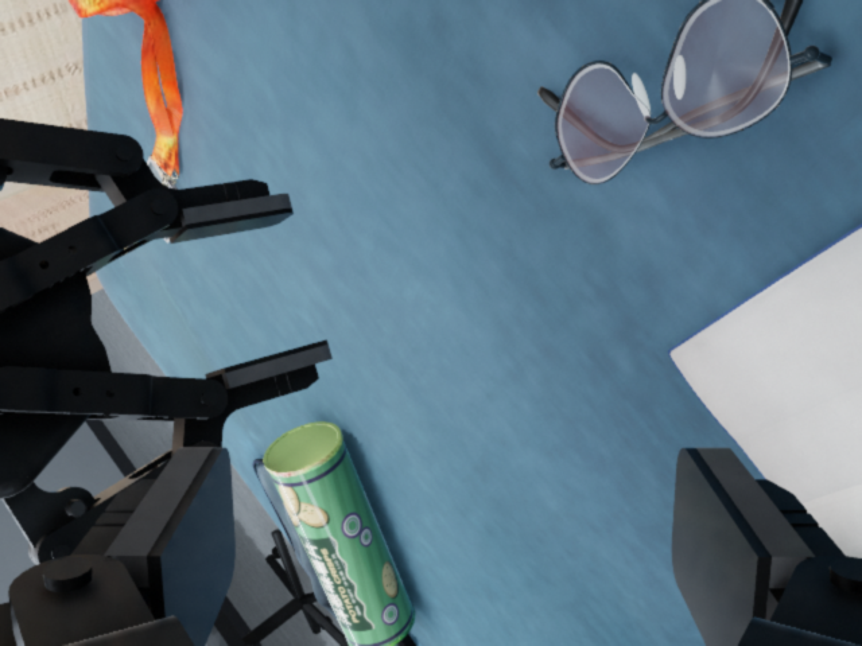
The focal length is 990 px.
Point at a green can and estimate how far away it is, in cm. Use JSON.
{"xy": [372, 579], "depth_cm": 82.7}
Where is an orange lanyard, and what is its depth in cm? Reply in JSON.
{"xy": [154, 27], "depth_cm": 66.3}
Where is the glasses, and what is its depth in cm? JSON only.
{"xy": [715, 69], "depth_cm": 33.1}
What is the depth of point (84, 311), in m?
0.29
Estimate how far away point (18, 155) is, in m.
0.29
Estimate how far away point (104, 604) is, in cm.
10.2
